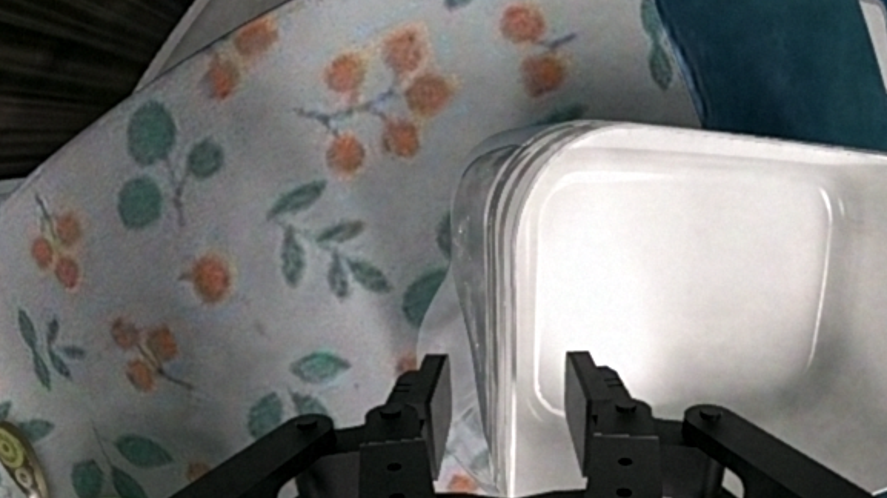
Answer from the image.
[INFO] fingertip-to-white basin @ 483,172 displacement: 0.8cm to the left, 6.2cm up and 3.1cm forward
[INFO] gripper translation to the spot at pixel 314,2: 9.9cm to the left, 15.5cm up and 12.0cm forward
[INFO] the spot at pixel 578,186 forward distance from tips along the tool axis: 10.4cm
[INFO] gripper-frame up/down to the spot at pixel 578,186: 5.5cm up
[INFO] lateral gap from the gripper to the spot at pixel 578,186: 3.4cm to the right
